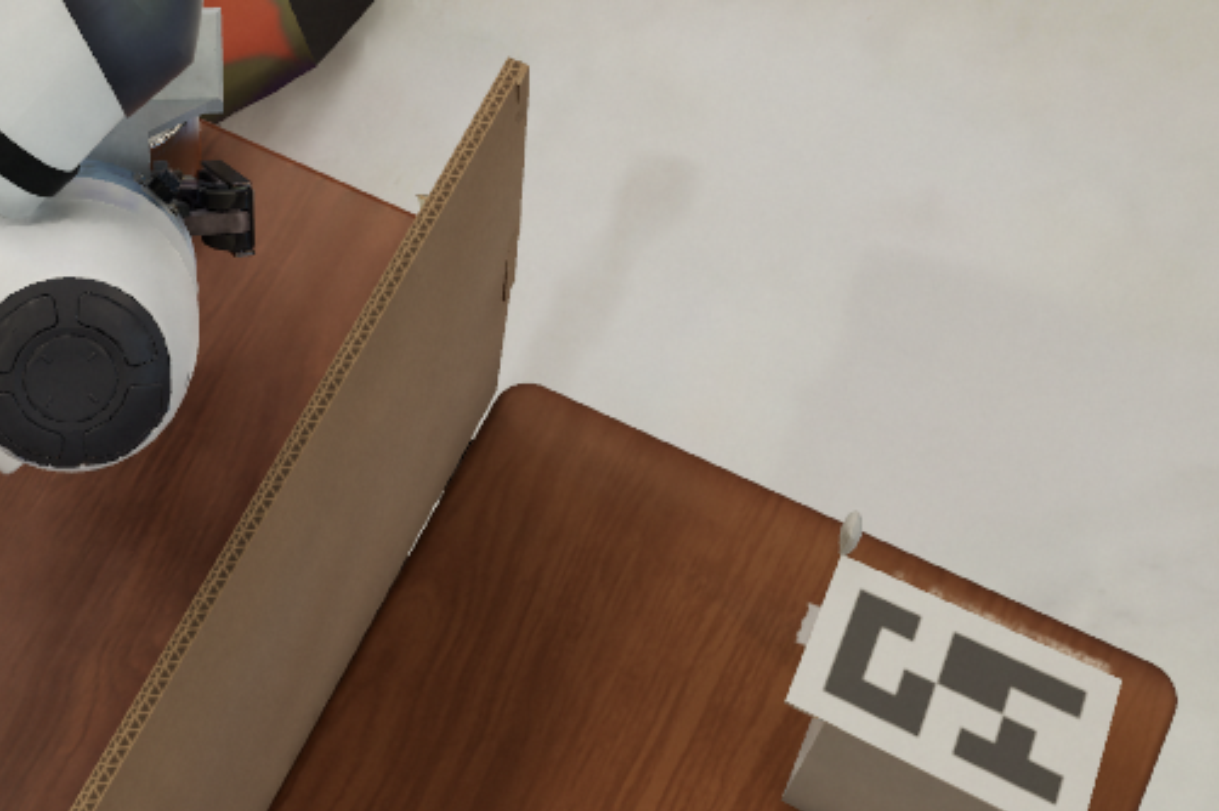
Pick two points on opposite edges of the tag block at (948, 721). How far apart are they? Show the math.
Real span ≈ 14.6 cm
Opposite edges: (806, 649), (1090, 794)
Apparent span = √((1090 - 806)² + (794 - 649)²) = 319 px
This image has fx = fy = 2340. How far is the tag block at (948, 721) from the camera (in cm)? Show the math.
Depth = focal length × real span / apparent span = 2340 × 14.6 / 319 = 107.1 cm
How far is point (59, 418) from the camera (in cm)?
79.1
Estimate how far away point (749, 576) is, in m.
1.256
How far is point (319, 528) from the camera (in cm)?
102.1
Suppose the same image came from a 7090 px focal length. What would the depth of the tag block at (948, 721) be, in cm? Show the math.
Depth = focal length × real span / apparent span = 7090 × 14.6 / 319 = 324.5 cm
